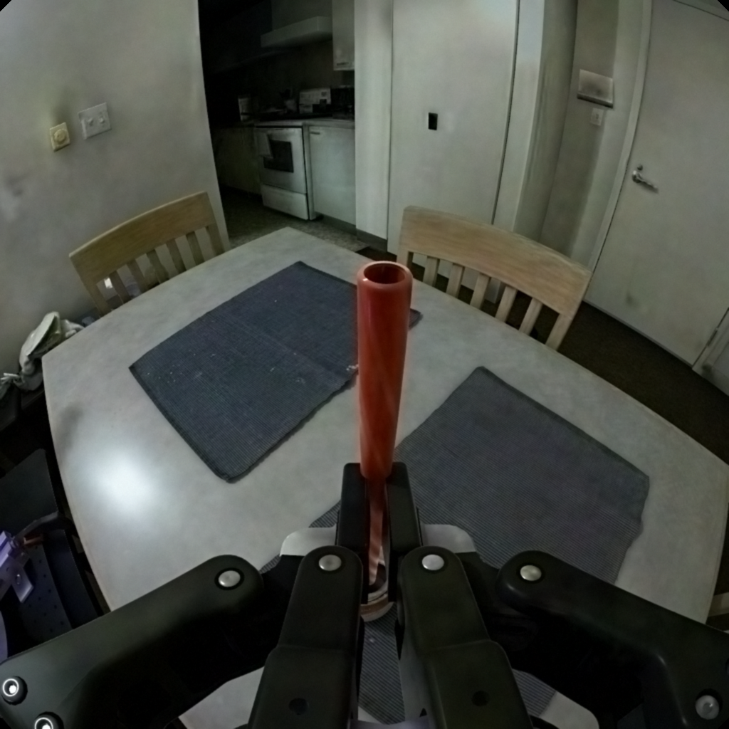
Q1. How much distance separates the camera from the chair at (553, 287)? Round it.
A1. Approx. 59 centimeters

Q2. Report the depth value at the table mat at (249, 384). Round it.
A2. Approx. 50 centimeters

Q3. How far does the camera sit from the orange-red tube at (391, 286)? Round it.
A3. Approx. 5 centimeters

Q4. is the spot at pixel (68, 126) more distant from the lens than the spot at pixel (302, 301)
Reply YES or NO.
A4. YES

Q5. Which is nearer to the camera, would you say: the spot at pixel (518, 458) or the spot at pixel (333, 271)?
A5. The spot at pixel (518, 458)

Q6. I want to know how far the spot at pixel (171, 507) is from the camera. Round it.
A6. Approx. 36 centimeters

Q7. Say the depth of the spot at pixel (536, 105). Round it.
A7. Approx. 116 centimeters

